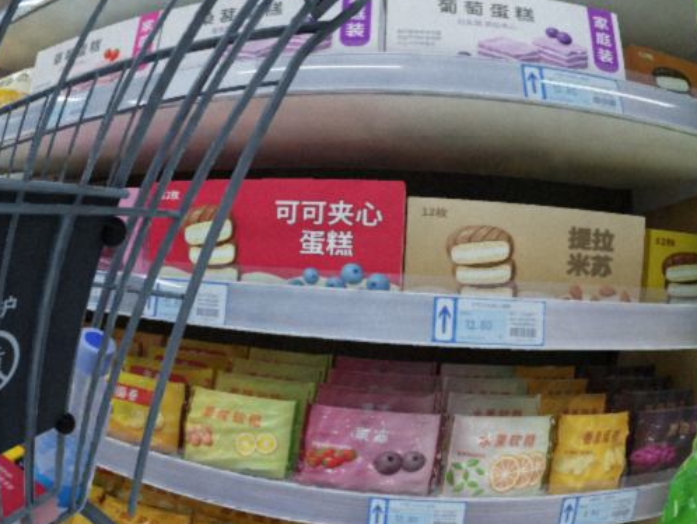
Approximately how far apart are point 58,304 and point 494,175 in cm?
67.4

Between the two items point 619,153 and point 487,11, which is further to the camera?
point 619,153

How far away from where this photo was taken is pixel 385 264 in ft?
1.079

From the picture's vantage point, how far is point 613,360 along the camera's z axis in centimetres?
63.8

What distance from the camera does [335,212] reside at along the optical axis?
0.332m

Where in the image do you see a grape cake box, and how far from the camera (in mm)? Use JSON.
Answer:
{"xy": [476, 10], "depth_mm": 299}

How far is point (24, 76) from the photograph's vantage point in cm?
39.6

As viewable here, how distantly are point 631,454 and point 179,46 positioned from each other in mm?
531

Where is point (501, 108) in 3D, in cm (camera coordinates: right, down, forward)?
(13.1, -13.3, 31.0)

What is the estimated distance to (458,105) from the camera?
0.318 meters

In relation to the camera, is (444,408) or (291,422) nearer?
(291,422)

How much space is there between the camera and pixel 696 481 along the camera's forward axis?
0.799ft

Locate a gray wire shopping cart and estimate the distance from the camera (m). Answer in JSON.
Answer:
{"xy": [3, 310], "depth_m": 0.117}

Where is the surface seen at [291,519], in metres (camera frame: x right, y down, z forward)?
(-0.059, 0.252, 0.335)

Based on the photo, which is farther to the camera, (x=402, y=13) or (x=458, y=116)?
(x=458, y=116)

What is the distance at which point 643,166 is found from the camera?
0.420 m

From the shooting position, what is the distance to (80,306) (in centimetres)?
16.4

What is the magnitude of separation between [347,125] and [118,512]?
61.5 cm

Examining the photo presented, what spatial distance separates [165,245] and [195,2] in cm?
42.5
